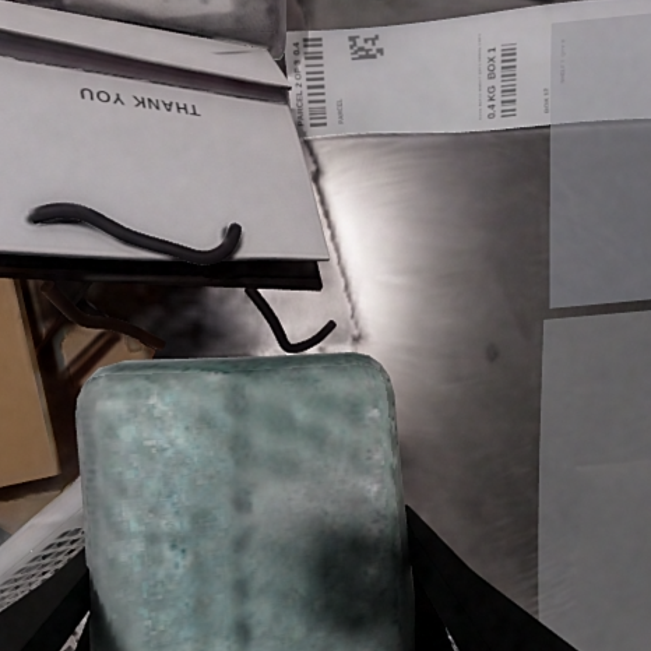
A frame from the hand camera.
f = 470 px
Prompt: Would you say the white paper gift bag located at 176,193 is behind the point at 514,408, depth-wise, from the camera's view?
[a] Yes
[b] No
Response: [b]

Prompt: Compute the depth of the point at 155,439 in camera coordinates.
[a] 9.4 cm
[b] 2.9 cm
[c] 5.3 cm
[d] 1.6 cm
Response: [a]

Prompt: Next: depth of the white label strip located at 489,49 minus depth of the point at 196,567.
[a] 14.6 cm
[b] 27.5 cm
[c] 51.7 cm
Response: [b]

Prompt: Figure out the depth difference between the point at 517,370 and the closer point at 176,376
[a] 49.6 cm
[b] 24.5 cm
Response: [b]

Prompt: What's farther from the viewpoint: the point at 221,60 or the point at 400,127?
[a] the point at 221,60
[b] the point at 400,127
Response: [b]

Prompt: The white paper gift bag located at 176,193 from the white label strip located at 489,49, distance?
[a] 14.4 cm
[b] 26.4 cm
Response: [b]

